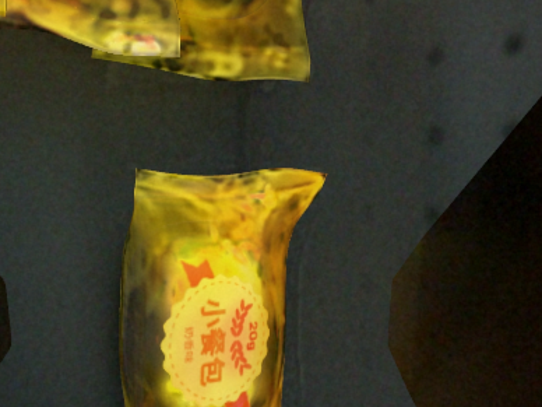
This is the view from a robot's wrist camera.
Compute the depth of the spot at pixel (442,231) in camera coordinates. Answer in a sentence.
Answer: Its depth is about 0.076 metres.
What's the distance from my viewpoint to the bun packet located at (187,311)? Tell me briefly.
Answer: 0.194 metres or so.
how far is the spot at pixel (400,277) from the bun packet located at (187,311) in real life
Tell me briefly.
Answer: Estimated: 0.112 metres.
